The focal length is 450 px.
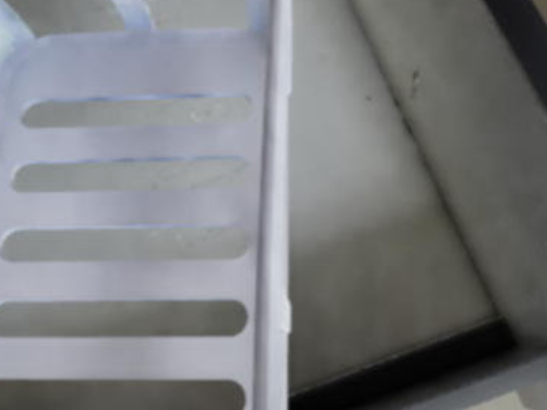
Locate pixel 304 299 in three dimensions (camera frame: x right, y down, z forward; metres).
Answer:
(0.023, 0.071, 0.324)

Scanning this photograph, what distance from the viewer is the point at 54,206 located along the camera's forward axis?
4.88 inches

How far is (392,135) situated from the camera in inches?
14.13

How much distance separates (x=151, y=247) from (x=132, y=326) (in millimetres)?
61

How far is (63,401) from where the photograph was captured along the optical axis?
31.7 centimetres

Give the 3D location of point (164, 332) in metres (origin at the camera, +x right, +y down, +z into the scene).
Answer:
(-0.079, 0.095, 0.326)

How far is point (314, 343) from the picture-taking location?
31.4cm

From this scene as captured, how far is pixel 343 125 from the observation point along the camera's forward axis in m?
0.366

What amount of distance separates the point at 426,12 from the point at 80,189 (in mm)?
282

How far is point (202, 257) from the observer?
1.121ft

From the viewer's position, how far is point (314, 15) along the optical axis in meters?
0.400

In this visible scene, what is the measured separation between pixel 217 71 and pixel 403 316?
0.243m

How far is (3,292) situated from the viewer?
117 millimetres

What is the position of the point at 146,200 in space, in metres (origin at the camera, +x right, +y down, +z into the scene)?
(-0.034, -0.001, 0.122)

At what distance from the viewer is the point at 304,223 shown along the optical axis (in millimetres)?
343
